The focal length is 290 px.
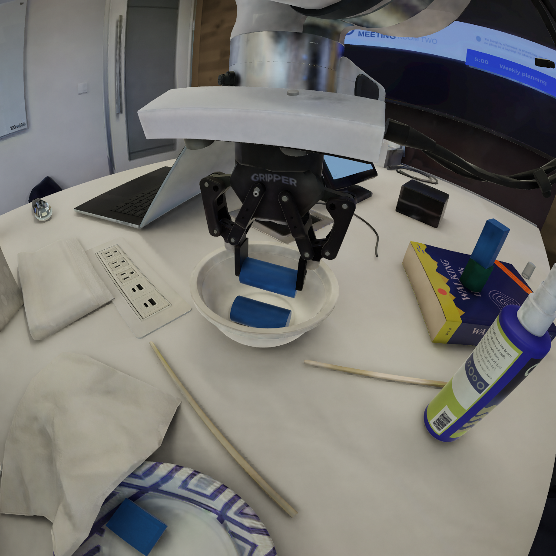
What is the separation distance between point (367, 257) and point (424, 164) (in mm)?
1000

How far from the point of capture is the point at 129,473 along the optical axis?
0.14 metres

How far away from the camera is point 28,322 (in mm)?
245

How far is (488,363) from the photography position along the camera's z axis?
6.31 inches

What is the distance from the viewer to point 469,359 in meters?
0.19

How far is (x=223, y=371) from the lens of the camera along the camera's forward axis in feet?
0.88

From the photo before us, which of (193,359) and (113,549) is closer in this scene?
(113,549)

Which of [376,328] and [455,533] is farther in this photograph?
[376,328]

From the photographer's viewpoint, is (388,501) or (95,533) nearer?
(95,533)

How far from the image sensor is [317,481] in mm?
187

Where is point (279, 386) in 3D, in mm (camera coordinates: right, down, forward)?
(1, 104, 260)

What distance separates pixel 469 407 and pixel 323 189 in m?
0.22

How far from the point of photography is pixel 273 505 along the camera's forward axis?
0.551ft

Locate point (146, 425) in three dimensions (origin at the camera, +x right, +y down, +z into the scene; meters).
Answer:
(-0.103, 0.115, 0.187)

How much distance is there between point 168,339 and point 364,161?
262 mm

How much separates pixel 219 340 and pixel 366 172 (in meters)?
0.60

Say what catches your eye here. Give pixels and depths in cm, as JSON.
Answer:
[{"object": "wooden chopstick", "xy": [208, 422], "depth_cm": 21.7}, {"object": "thin draped sheet", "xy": [74, 471], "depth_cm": 12.9}, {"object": "spray bottle", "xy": [455, 415], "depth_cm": 18.9}, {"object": "blue cylinder", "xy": [259, 279], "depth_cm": 28.9}, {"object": "blue block", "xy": [495, 240], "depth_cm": 29.0}, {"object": "white folded towel", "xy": [64, 279], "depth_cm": 32.9}]

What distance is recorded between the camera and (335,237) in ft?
0.78
